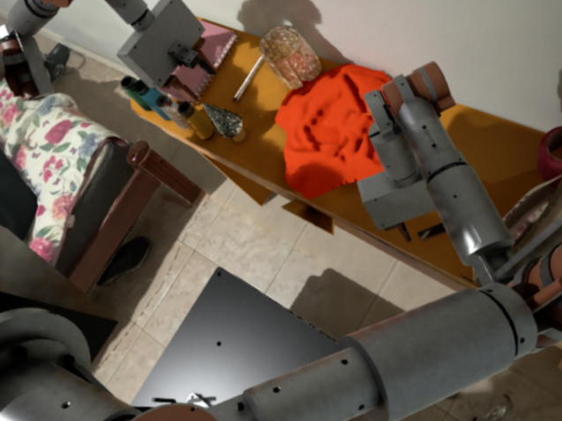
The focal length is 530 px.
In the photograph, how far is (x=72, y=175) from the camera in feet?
5.65

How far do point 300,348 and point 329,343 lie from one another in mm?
78

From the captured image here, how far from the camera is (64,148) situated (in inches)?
70.17

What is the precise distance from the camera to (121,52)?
0.90 m

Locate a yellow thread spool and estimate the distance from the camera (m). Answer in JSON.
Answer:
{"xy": [195, 120], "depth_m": 1.133}

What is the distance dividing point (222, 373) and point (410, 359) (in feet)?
3.58

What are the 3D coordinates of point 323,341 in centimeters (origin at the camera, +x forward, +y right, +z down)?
(133.3, 10.7, 33.1)

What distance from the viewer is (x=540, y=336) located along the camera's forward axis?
0.48 meters

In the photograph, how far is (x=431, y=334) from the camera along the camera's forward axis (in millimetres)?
404

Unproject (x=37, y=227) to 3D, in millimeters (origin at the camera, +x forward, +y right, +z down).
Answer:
(1698, -779, 54)

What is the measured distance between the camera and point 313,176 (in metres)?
1.01

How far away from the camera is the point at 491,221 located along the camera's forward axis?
0.56 m

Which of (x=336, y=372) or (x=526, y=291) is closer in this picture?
(x=336, y=372)

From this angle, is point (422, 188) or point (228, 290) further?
point (228, 290)

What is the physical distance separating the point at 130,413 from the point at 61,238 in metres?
1.38

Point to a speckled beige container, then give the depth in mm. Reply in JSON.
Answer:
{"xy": [303, 63], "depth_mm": 1078}

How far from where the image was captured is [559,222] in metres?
0.45

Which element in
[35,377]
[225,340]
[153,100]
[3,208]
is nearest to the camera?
[35,377]

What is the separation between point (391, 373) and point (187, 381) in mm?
1152

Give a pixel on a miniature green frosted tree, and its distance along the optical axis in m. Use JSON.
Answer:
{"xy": [222, 117], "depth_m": 1.080}
